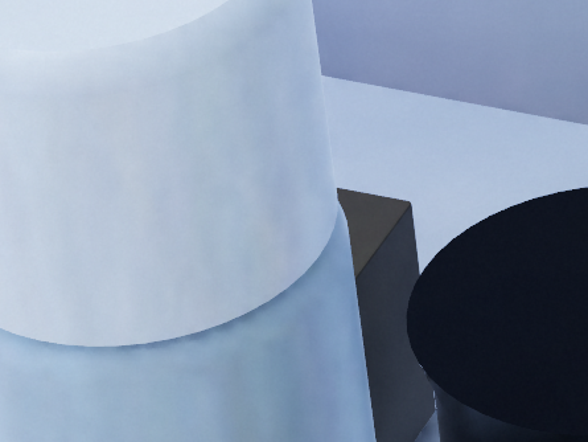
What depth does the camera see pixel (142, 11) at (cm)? 54.6
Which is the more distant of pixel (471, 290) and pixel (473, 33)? pixel (473, 33)
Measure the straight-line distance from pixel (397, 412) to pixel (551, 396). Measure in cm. 8.6
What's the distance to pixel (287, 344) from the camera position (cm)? 57.4
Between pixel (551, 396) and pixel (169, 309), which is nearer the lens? pixel (169, 309)
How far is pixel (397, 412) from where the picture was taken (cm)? 77.7
